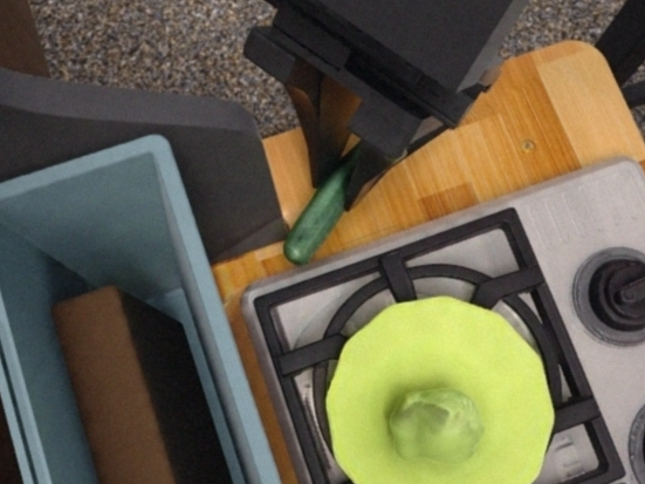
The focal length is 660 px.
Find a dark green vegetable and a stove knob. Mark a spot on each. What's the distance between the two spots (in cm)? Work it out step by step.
Dark green vegetable: pixel (311, 219), depth ~ 32.5 cm
Stove knob: pixel (636, 301), depth ~ 31.2 cm
Gap in the image plane ~ 15.8 cm
Depth gap = 32.5 - 31.2 = 1.3 cm
Distance = sqrt(gap in the image plane**2 + depth gap**2) = sqrt(15.8**2 + 1.3**2) = 15.9 cm
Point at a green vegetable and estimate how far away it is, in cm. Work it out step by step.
Pixel: (422, 424)
Edge pixels: (389, 426), (484, 426)
Apparent size = 484 - 389 = 95 px
Real size ~ 3.8 cm
Distance = focal length * real size / apparent size = 660 * 3.8 / 95 = 26.4 cm
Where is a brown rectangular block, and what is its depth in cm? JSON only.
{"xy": [158, 477], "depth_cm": 18.2}
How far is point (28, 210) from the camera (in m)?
0.178
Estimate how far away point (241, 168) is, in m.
0.228
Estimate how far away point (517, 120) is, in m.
0.357
